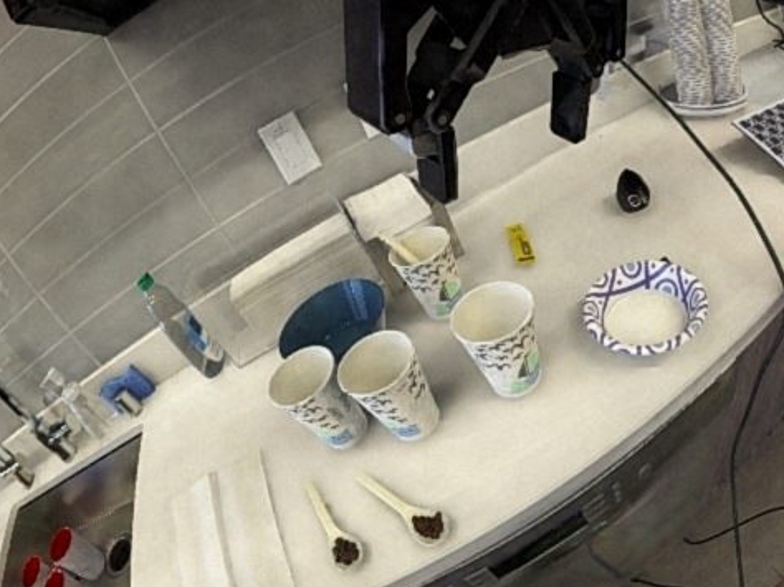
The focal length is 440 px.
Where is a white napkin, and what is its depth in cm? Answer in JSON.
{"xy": [245, 564], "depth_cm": 42.1}
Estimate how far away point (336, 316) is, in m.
0.706
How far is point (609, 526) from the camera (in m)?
0.519
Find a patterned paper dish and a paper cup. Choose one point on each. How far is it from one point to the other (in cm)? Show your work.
Patterned paper dish: pixel (659, 318), depth ≈ 48.8 cm
Paper cup: pixel (475, 318), depth ≈ 49.4 cm
Offset across the image ≈ 22.6 cm
Depth offset = 49.4 - 48.8 = 0.6 cm
Straight-line distance = sqrt(offset across the image^2 + depth offset^2) = sqrt(22.6^2 + 0.6^2) = 22.6 cm
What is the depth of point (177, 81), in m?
0.599
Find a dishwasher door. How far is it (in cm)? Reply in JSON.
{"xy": [592, 533], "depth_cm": 50.4}
